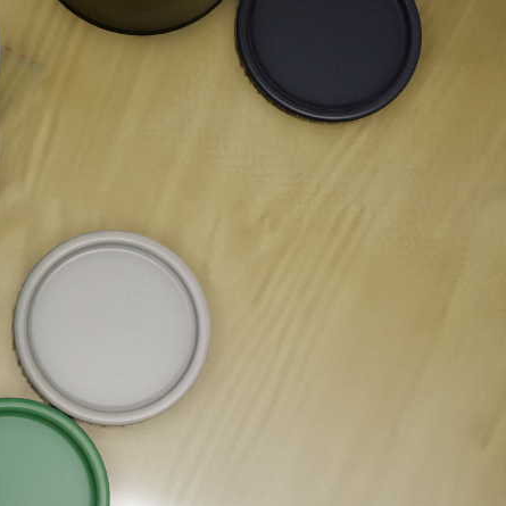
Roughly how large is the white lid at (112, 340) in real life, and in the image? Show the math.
True size ≈ 8.8 cm
Opposite edges: (112, 229), (112, 426)
Size in the image = 426 - 229 = 197 px
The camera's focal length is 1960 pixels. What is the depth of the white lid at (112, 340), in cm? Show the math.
Distance from the camera = focal length · true size / size in the image = 1960 · 8.8 / 197 = 87.6 cm
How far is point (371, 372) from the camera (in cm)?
87.4
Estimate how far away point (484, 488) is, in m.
0.868
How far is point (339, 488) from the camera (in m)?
0.863
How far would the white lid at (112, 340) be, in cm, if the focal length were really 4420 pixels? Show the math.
Distance from the camera = focal length · true size / size in the image = 4420 · 8.8 / 197 = 197.4 cm
